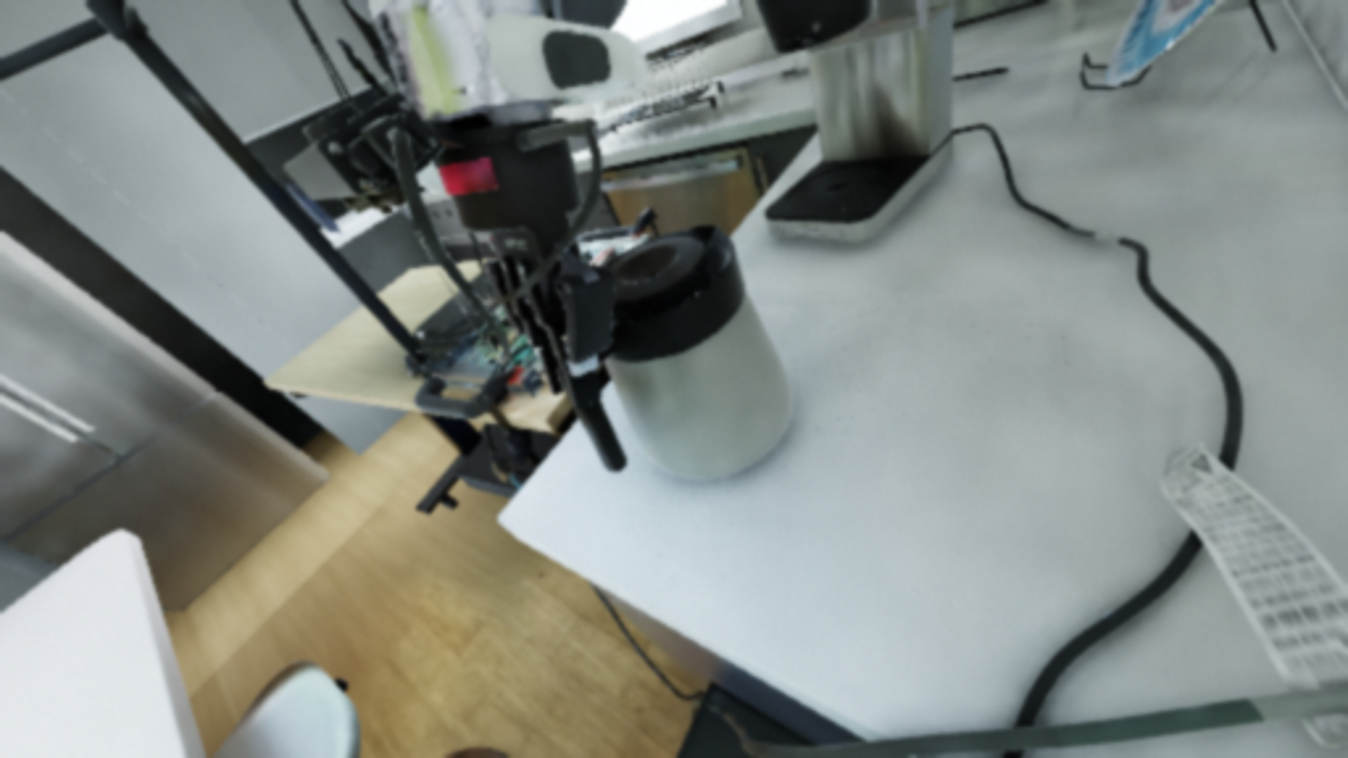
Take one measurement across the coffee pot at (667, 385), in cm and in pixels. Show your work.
Real size ~ 12.9 cm
Edges: (616, 387), (763, 326)
Size in pixels = sqrt((763 - 616)**2 + (387 - 326)**2) = 159 px
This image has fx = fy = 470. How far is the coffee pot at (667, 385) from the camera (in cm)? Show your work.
Distance from the camera = focal length * real size / size in pixels = 470 * 12.9 / 159 = 38.1 cm
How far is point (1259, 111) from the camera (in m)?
0.52
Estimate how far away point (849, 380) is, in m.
0.45
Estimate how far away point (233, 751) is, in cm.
82.0
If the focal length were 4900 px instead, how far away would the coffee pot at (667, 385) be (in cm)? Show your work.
Distance from the camera = focal length * real size / size in pixels = 4900 * 12.9 / 159 = 397.5 cm
